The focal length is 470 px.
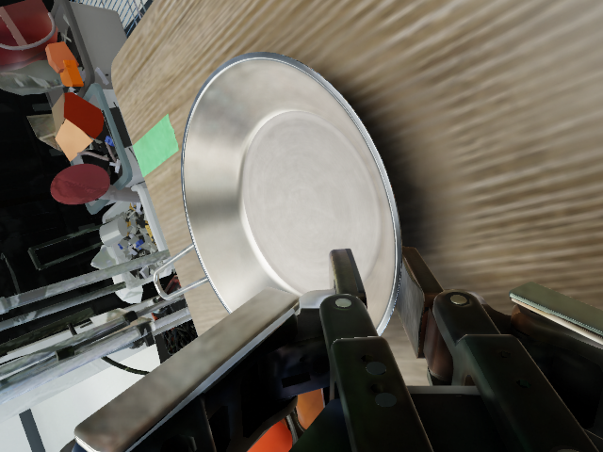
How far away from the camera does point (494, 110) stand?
14.6cm

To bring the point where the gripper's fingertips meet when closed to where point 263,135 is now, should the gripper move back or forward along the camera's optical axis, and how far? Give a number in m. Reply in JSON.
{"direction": "forward", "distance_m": 0.055}

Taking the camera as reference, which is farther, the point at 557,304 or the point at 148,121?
the point at 148,121

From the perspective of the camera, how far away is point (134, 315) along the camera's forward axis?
1.176 meters

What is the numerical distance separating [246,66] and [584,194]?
130 millimetres

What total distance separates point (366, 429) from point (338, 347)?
0.023 metres

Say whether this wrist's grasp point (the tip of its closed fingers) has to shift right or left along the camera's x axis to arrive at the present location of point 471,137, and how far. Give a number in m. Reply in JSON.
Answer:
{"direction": "right", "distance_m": 0.030}

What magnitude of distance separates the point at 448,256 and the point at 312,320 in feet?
0.229

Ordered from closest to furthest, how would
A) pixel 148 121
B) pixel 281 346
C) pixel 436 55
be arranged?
pixel 281 346, pixel 436 55, pixel 148 121

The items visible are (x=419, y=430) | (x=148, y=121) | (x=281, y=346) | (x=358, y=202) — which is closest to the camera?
(x=419, y=430)

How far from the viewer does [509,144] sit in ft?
0.477

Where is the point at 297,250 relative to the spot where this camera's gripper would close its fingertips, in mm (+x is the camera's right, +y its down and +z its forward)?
(-27, -5, 59)

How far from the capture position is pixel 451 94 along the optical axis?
0.155 m

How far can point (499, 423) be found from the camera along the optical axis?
82 millimetres

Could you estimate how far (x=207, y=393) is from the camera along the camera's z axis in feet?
0.301

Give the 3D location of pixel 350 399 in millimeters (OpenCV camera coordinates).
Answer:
(9, 31, 83)

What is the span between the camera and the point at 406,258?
6.09 inches

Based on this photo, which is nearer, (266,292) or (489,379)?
(489,379)

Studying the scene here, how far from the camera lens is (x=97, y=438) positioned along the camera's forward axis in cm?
7.5

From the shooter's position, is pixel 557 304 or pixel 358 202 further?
pixel 358 202

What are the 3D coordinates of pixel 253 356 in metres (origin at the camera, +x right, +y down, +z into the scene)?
(-0.011, 0.029, 0.105)

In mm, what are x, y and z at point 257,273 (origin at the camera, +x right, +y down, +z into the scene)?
(-23, 25, 247)

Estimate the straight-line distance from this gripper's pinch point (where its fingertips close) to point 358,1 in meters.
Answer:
0.100

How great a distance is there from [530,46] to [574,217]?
5.1 centimetres

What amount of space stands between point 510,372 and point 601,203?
7.0 cm

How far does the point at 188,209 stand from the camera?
9.80 inches
